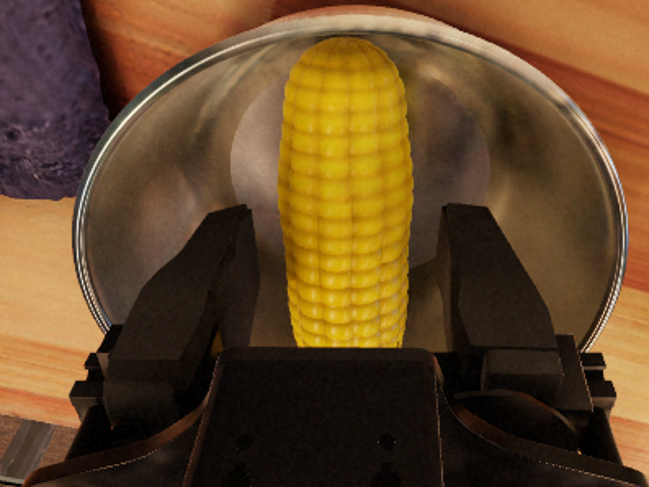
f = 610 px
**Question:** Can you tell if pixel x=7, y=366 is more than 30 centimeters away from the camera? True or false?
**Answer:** false

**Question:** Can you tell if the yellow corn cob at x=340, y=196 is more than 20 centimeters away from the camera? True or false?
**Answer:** false

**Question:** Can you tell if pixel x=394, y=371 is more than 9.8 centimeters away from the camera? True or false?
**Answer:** false

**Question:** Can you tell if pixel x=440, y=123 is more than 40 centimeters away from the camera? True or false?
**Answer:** false

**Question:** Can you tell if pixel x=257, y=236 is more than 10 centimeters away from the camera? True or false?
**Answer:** true

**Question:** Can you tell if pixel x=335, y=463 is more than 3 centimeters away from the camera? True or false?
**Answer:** true

